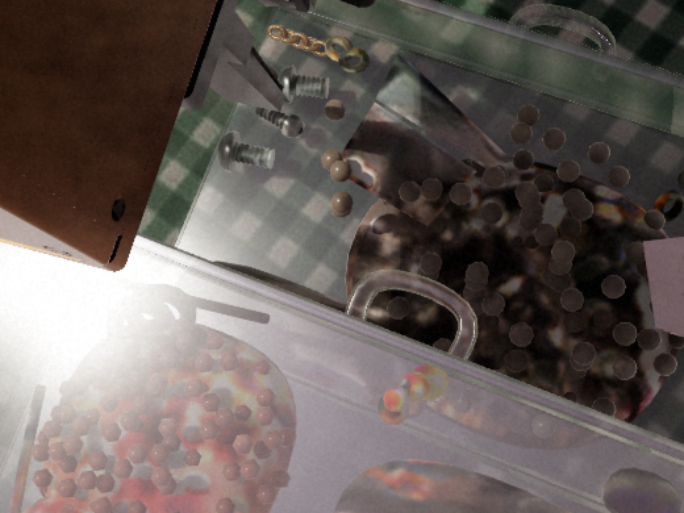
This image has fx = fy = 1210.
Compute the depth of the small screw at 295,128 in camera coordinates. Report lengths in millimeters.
351

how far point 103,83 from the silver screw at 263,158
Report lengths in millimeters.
153

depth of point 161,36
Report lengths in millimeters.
215

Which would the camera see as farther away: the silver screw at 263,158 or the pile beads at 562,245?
silver screw

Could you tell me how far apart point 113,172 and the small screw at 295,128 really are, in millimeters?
145

